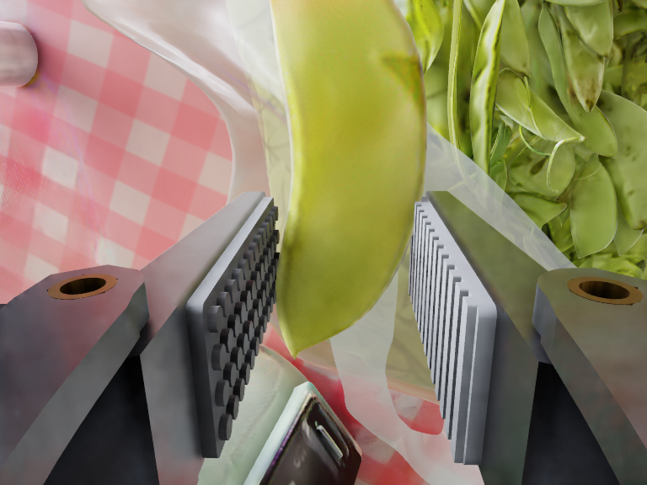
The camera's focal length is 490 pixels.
Quick one: the loose pea pod at [332, 122] nearer the lens than the spot at pixel [523, 418]?
No

Please tell me the depth of the spot at pixel [338, 77] as seen from the camera. No need to be exact. Spell it out.
Ten centimetres

The spot at pixel [643, 86] is how far from the camera? No need to be exact. Spell it out.
Twenty-seven centimetres

How far back from the lens is the spot at pixel [359, 104]? No need to be exact. Spell it out.
Ten centimetres

